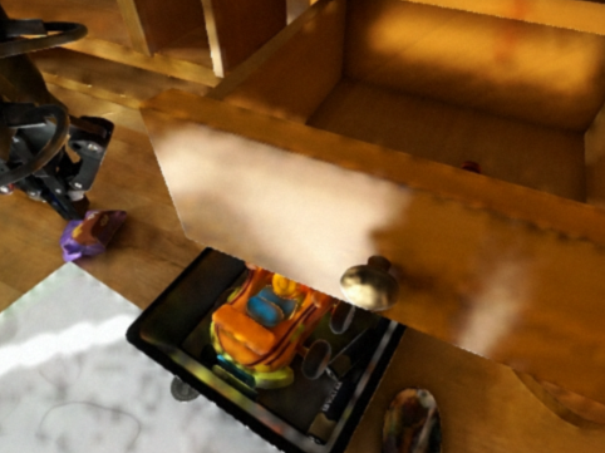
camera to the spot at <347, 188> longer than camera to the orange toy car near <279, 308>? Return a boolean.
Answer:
False
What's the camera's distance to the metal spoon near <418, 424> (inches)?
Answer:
11.3
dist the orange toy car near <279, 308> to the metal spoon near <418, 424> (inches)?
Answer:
5.2
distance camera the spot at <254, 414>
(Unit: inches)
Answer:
9.9
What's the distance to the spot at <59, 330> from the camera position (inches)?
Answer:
13.5
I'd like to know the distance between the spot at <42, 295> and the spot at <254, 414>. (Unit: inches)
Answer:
9.4
